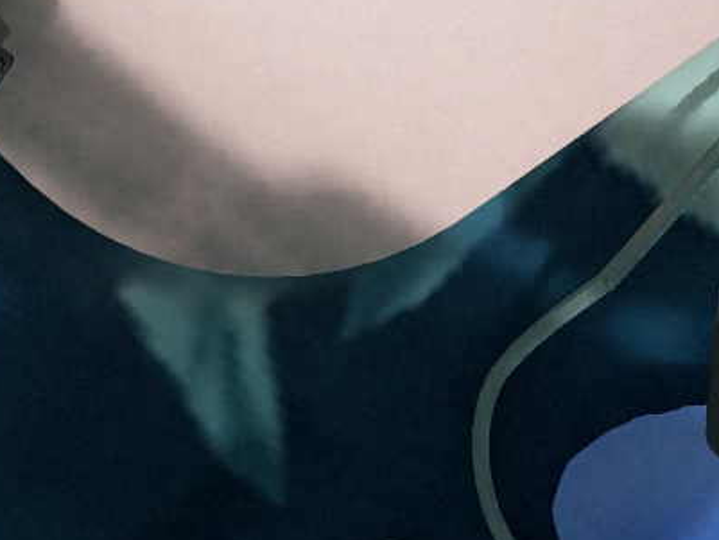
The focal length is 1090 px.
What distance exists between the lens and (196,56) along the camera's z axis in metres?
0.19

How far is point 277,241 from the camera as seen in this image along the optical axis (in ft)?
0.69

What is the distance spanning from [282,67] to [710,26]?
0.258 ft

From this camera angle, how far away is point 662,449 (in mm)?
240

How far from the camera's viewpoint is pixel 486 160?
0.20 metres

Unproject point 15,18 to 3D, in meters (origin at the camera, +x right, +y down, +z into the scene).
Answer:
(-0.058, -0.043, 0.185)

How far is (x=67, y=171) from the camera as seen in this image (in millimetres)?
199

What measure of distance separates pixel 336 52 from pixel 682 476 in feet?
0.41

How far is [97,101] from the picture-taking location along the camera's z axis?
0.633 feet

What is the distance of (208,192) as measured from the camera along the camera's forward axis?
0.20 meters

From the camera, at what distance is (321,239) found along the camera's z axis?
21.0 centimetres

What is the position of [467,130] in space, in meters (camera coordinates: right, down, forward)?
(0.020, -0.026, 0.201)

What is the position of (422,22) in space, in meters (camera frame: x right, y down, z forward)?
(0.011, -0.044, 0.191)

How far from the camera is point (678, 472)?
0.24m
